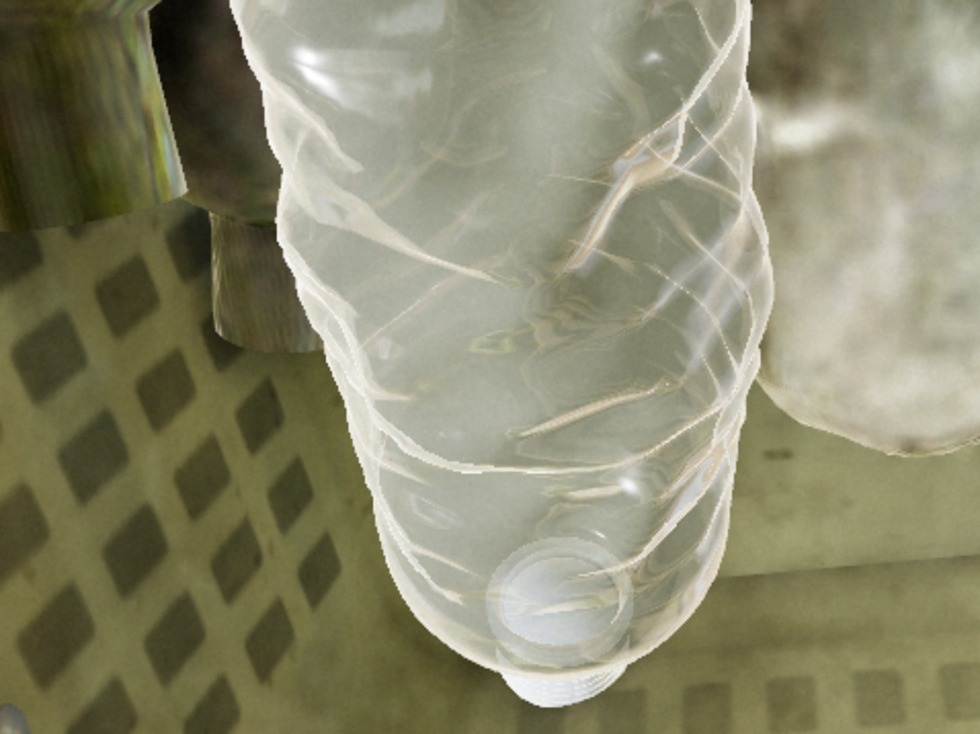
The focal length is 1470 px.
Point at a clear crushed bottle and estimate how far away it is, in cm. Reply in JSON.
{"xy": [478, 245], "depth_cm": 18.6}
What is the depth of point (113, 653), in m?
0.249
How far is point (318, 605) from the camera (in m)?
0.315
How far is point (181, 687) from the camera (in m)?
0.266
